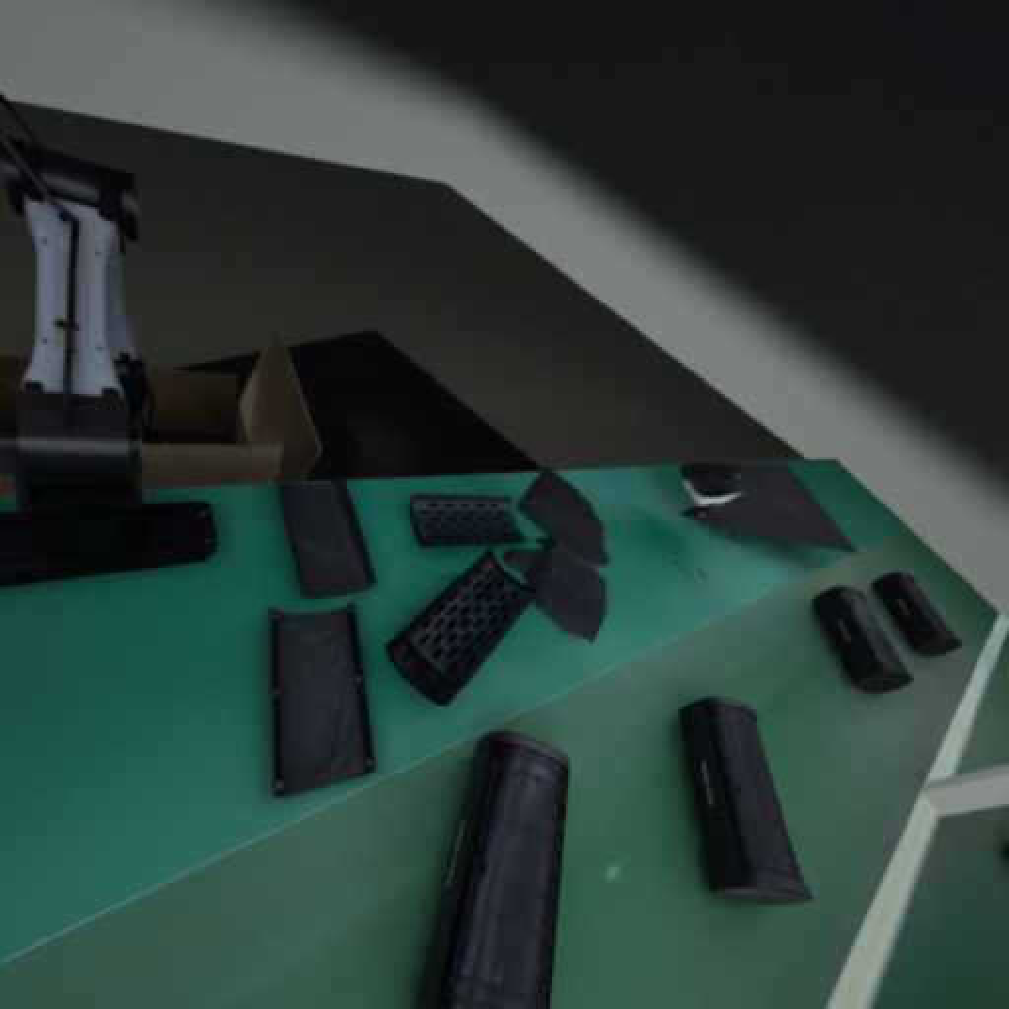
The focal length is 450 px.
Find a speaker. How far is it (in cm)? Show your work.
Position in the image: (935, 629)
Opposite edges: (898, 627), (931, 603)
Size in pixels = √((931 − 898)² + (627 − 603)²) = 41 px
True size ≈ 10.6 cm
Depth = focal length × true size / size in pixels = 450 × 10.6 / 41 = 116.3 cm
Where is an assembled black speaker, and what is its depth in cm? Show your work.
Position in the image: (738, 836)
Opposite edges: (697, 817), (776, 793)
Size in pixels = √((776 − 697)² + (817 − 793)²) = 83 px
True size ≈ 10.0 cm
Depth = focal length × true size / size in pixels = 450 × 10.0 / 83 = 54.2 cm
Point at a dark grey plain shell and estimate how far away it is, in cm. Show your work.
Position in the image: (339, 548)
Opposite edges: (289, 539), (360, 524)
Size in pixels = √((360 − 289)² + (539 − 524)²) = 73 px
True size ≈ 9.0 cm
Depth = focal length × true size / size in pixels = 450 × 9.0 / 73 = 55.5 cm
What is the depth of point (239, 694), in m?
0.442
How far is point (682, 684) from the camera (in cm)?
72.1
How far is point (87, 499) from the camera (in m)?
0.399
